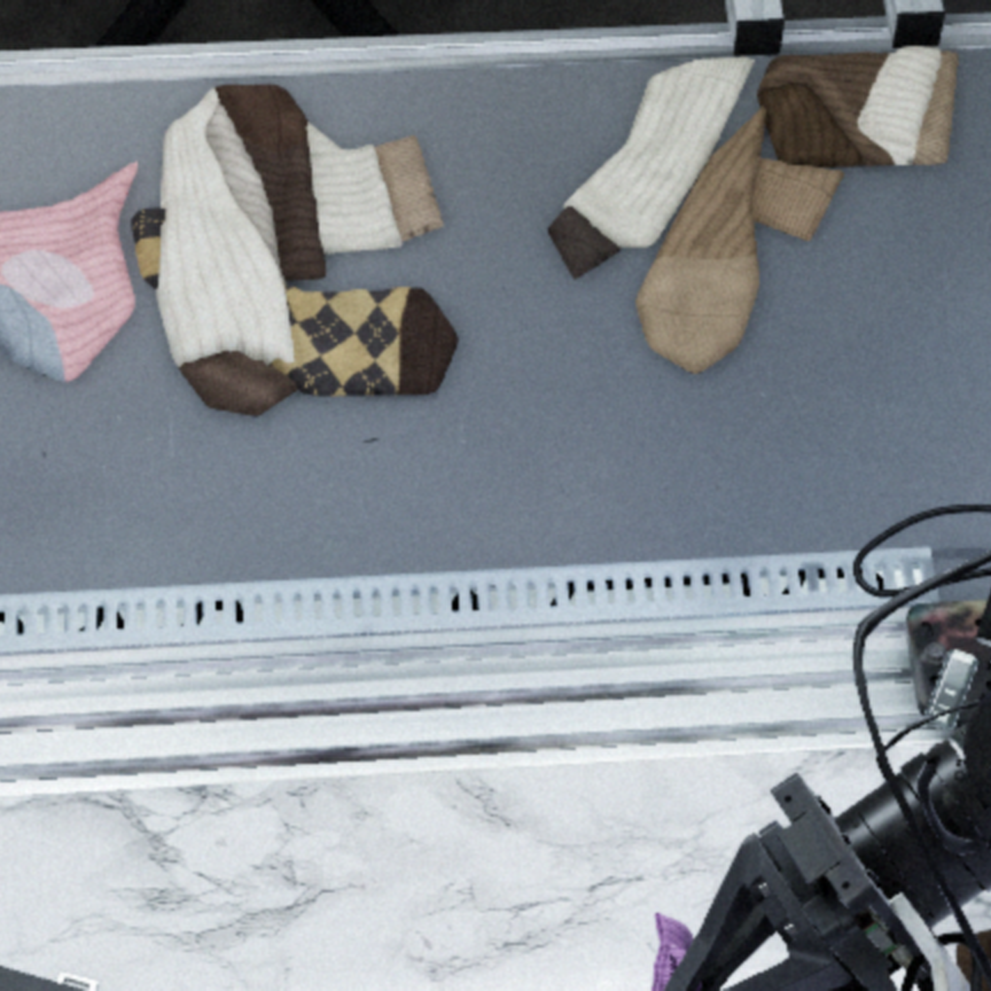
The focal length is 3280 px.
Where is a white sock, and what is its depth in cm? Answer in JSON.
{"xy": [219, 292], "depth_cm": 192.6}
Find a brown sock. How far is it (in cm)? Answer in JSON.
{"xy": [852, 99], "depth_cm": 204.6}
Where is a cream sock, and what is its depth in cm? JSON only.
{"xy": [664, 131], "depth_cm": 202.5}
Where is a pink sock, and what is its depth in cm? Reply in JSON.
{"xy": [35, 297], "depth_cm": 193.1}
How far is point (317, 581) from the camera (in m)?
1.83
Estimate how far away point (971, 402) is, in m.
1.93
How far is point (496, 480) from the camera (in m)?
1.88
